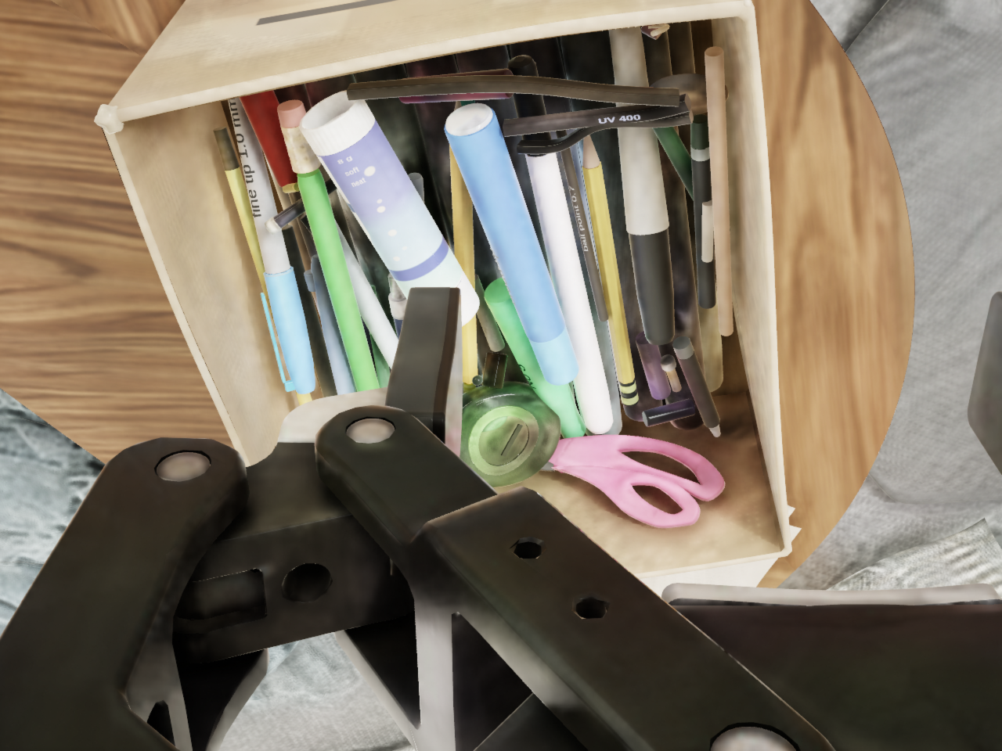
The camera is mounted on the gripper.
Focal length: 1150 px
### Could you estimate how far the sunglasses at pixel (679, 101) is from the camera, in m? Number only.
0.358

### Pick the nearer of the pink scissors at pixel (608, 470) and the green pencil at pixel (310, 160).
green pencil

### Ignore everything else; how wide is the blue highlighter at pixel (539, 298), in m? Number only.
0.017

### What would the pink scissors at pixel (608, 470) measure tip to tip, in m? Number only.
0.062

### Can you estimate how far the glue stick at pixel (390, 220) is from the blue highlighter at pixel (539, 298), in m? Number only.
0.065

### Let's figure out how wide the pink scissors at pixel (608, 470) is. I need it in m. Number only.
0.033

